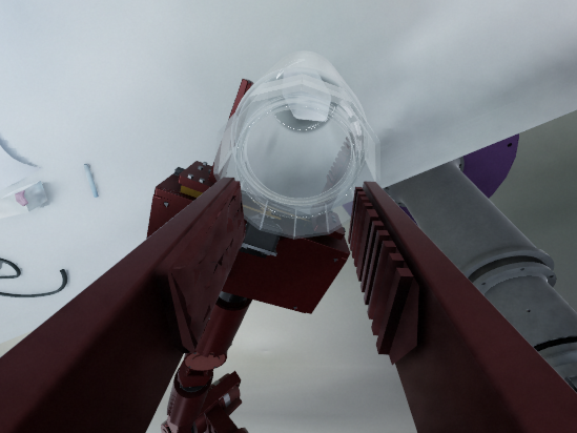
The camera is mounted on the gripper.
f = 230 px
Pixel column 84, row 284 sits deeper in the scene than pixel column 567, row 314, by sixteen centimetres.
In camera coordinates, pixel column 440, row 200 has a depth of fifty-four centimetres.
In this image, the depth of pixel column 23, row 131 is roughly twenty-eight centimetres.
